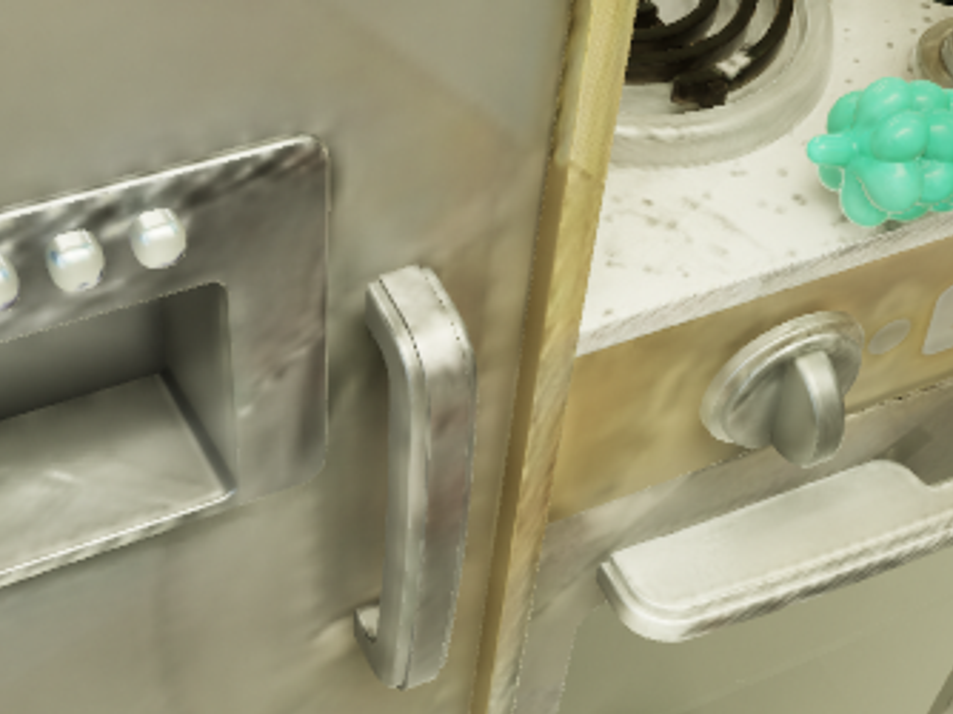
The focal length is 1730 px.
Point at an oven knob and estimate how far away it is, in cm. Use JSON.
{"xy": [791, 401], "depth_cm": 52.8}
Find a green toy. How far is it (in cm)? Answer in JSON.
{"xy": [937, 167], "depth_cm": 48.8}
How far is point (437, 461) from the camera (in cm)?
43.5
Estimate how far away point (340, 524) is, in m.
0.499
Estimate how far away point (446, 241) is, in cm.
42.6
